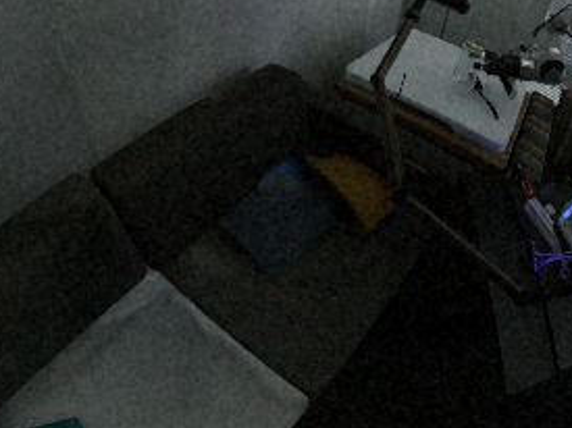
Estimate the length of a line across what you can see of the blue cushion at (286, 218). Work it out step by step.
Actual size ≈ 22.1 cm
Endpoints: (255, 187), (311, 243)
Size in the image = √((311 − 255)² + (243 − 187)²) = 79 px
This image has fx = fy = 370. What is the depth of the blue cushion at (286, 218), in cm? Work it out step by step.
Depth = focal length × actual size / size in the image = 370 × 22.1 / 79 = 103.5 cm
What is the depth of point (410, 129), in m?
1.114
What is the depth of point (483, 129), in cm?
101.1
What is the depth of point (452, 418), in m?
1.059
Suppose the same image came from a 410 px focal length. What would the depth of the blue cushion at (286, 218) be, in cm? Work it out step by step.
Depth = focal length × actual size / size in the image = 410 × 22.1 / 79 = 114.7 cm
